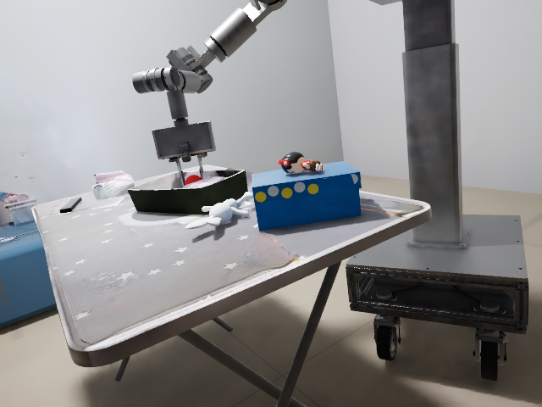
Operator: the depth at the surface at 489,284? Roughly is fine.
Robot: 1.1 m
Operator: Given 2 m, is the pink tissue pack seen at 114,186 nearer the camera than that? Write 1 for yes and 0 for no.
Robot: 1
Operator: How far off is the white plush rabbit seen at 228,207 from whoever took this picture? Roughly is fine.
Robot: 0.9 m
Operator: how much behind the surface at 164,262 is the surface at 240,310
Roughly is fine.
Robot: 1.2 m
